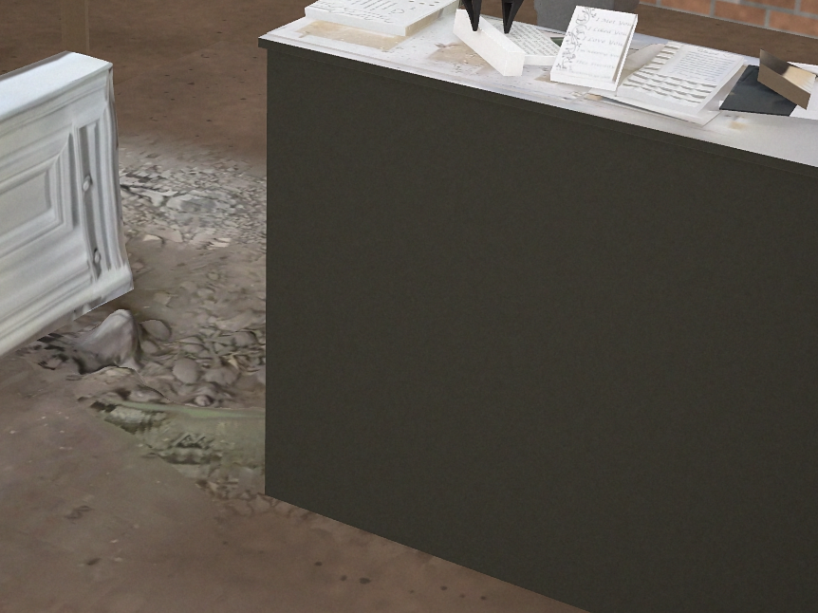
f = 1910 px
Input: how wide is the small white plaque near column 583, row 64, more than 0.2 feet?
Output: yes
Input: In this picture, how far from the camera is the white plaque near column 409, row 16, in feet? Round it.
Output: 12
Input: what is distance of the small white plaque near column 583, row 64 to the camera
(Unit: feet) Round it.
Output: 11
